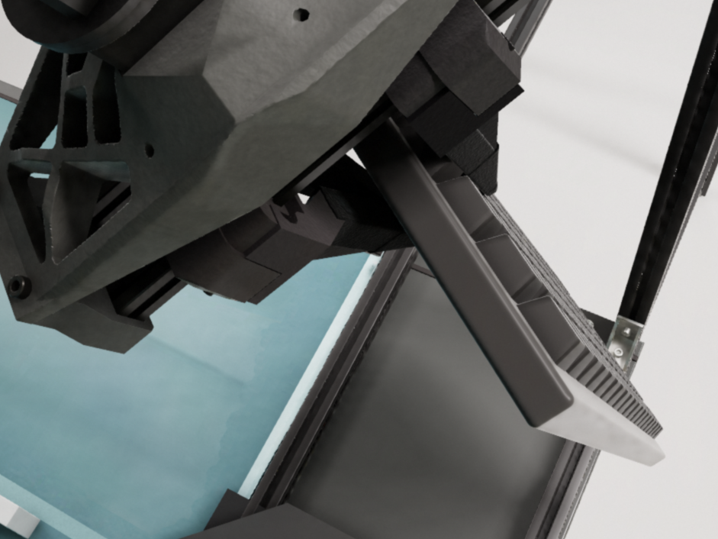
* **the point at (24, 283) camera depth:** 21.7 cm
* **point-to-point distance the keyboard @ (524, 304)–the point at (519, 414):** 50.9 cm
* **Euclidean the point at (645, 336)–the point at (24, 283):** 141.2 cm
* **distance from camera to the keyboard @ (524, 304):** 24.2 cm
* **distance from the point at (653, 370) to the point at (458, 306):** 134.2 cm
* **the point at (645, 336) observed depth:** 153.0 cm
